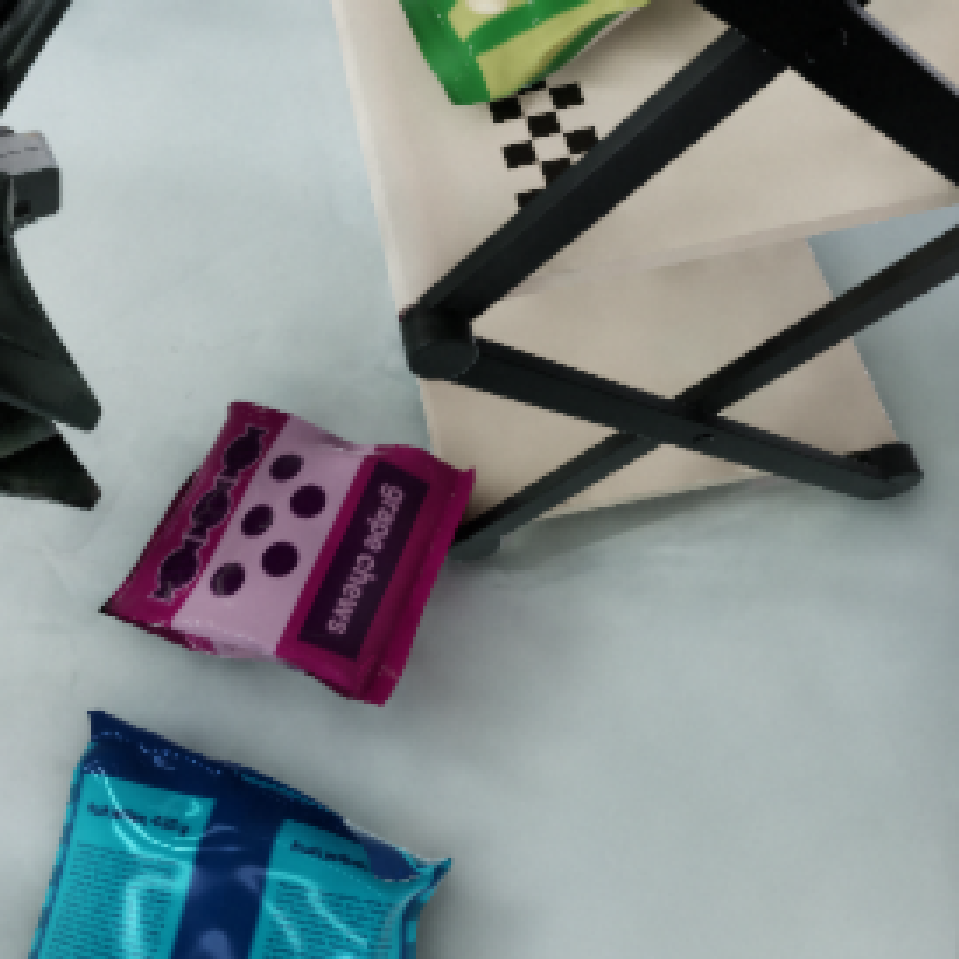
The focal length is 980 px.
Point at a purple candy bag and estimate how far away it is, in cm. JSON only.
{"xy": [348, 603], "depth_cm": 47.3}
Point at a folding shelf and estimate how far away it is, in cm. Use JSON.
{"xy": [530, 274], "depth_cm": 33.1}
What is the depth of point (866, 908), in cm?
45.4
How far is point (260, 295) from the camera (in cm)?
65.0
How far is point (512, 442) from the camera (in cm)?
54.9
